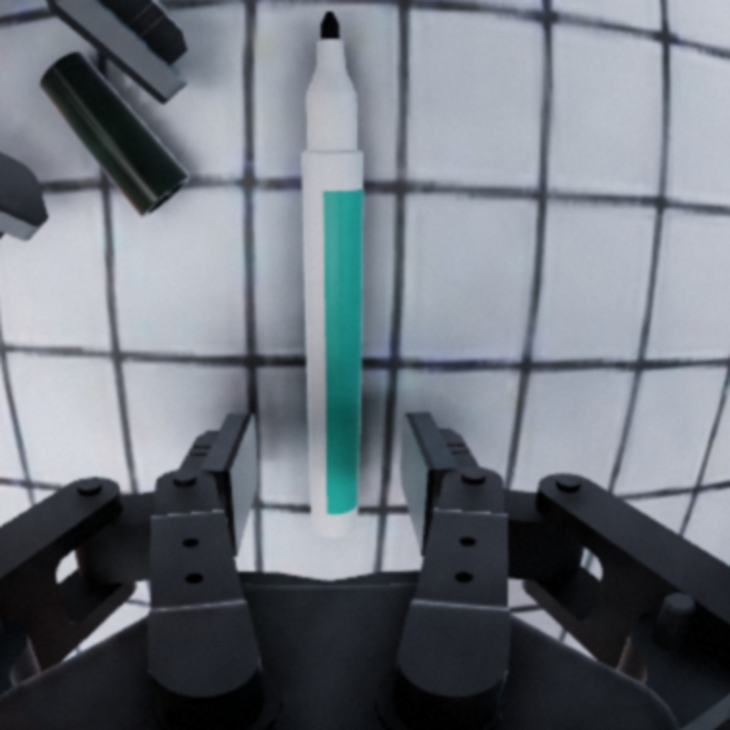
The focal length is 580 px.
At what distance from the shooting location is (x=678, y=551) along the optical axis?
0.084m

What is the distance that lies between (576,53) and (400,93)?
0.049 meters

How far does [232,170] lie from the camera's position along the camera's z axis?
13.5 centimetres

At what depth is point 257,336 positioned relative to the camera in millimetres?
151

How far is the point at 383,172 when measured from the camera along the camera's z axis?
0.453ft

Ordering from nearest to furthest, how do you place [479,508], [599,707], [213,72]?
[599,707] < [479,508] < [213,72]

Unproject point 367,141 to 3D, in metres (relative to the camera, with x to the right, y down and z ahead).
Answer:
(0.001, -0.054, 0.135)

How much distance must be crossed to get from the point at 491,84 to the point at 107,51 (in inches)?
3.61

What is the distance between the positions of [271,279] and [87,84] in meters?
0.067

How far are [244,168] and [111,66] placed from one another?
0.147 feet

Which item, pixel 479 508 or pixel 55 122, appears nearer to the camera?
pixel 479 508

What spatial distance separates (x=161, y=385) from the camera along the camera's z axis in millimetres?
155

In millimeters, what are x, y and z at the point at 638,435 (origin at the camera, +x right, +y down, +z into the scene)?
(87, 24, 172)

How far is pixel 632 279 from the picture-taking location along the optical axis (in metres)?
0.152

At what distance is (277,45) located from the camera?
12.4 centimetres

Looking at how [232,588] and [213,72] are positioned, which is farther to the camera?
[213,72]

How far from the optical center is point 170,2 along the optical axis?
11.8cm
